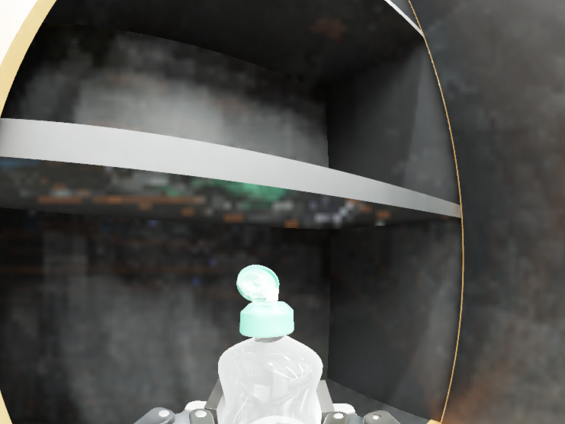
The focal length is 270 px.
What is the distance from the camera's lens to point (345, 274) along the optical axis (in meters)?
0.489

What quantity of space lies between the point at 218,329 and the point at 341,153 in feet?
1.307

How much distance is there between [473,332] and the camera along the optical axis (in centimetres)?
25.4

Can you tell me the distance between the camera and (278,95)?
1.631 ft

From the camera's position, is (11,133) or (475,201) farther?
(475,201)

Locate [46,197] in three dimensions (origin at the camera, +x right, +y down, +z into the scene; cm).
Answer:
(-20.1, -1.2, 16.3)

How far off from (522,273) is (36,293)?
0.590 m

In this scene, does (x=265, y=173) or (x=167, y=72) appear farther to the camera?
(x=167, y=72)

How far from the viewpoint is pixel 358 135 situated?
1.586ft

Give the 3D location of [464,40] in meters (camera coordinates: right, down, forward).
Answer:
(0.253, -0.238, 0.253)

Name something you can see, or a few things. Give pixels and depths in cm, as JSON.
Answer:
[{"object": "clear dish soap bottle", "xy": [252, 380], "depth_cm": 11.5}]

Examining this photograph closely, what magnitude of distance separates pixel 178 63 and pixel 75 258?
1.149 feet

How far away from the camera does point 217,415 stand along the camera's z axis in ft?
0.366

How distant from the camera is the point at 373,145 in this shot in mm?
453

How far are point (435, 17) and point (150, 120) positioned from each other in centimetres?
48.2

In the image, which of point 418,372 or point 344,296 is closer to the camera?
point 418,372

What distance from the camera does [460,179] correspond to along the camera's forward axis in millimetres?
299

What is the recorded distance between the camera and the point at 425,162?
36.4 cm
